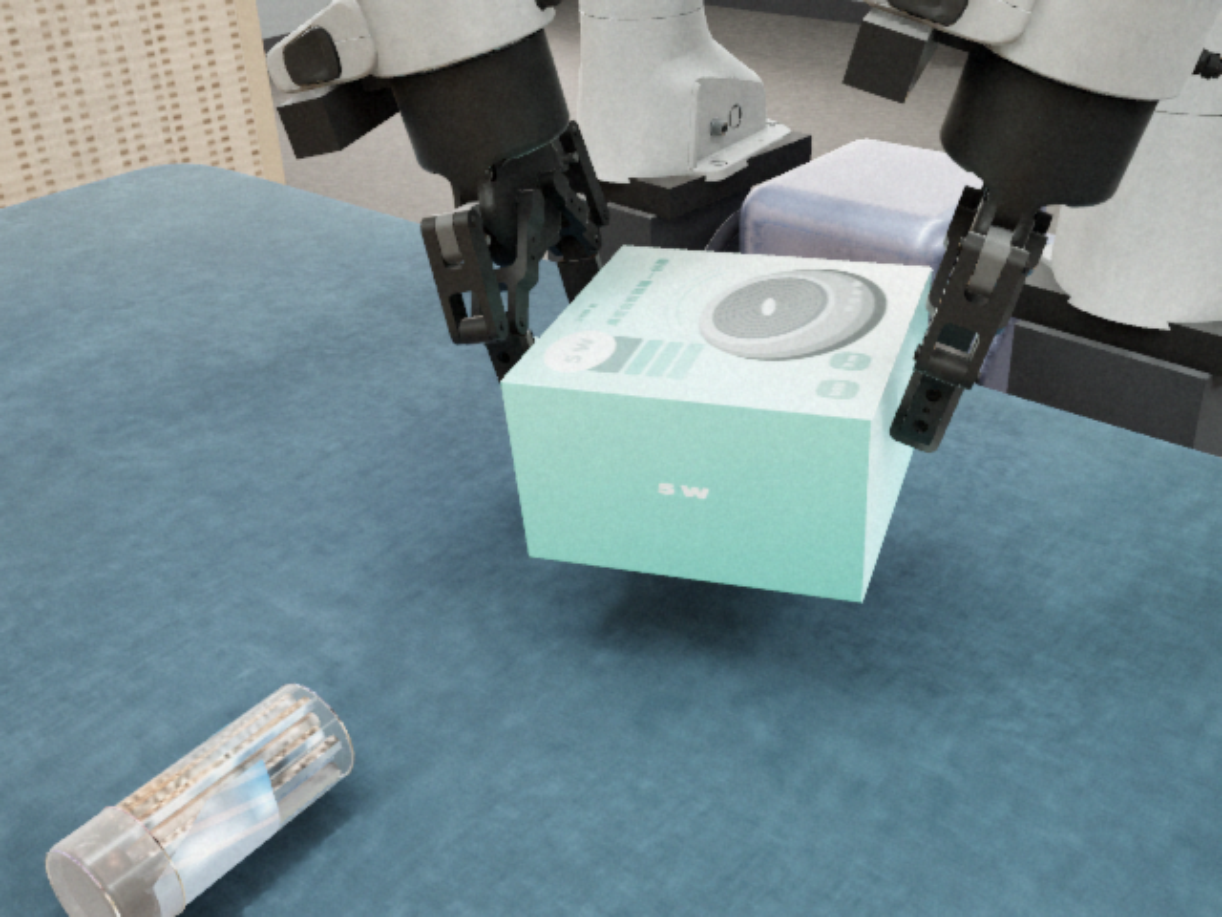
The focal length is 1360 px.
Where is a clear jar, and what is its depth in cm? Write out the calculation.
Position in the image: (252, 782)
Edges: (159, 848), (337, 715)
Apparent size = √((337 − 159)² + (848 − 715)²) = 222 px
True size ≈ 8.9 cm
Depth = focal length × true size ÷ apparent size = 1360 × 8.9 ÷ 222 = 54.5 cm
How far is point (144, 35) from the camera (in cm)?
172.2
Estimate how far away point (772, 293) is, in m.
0.650
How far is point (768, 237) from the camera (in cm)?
116.5
